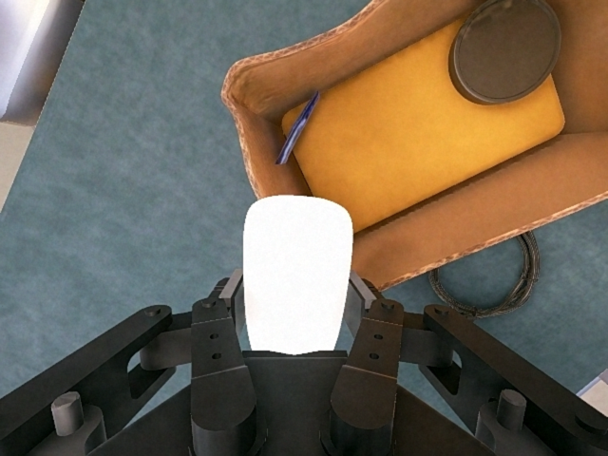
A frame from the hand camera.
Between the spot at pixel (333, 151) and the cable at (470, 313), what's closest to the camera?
the spot at pixel (333, 151)

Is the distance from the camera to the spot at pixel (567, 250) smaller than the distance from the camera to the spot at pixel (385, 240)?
no

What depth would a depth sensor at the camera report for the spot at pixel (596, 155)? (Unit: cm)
about 18.6 cm

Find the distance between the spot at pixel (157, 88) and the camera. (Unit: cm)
about 31.6 cm

